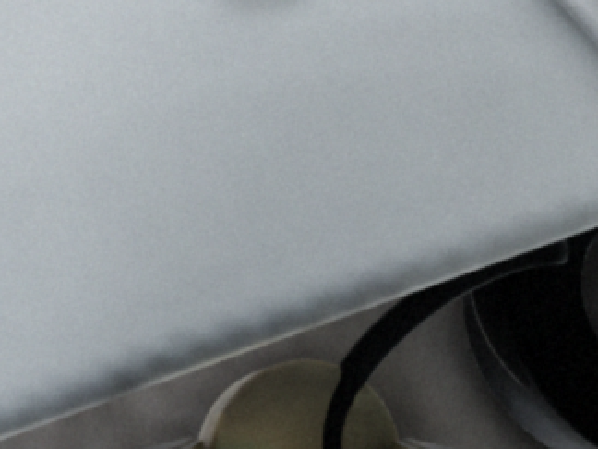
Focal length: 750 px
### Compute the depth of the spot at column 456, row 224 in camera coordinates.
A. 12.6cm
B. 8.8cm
B.

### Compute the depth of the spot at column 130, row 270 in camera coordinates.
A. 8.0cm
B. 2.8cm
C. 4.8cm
A.

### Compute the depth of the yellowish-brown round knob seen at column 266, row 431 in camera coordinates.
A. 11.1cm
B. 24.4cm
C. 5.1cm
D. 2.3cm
A.

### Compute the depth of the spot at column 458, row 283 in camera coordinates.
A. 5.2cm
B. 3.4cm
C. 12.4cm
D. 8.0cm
C.

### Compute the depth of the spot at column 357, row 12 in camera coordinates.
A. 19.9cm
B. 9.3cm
B.

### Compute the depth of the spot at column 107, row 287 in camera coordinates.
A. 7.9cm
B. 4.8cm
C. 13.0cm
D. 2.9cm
A.

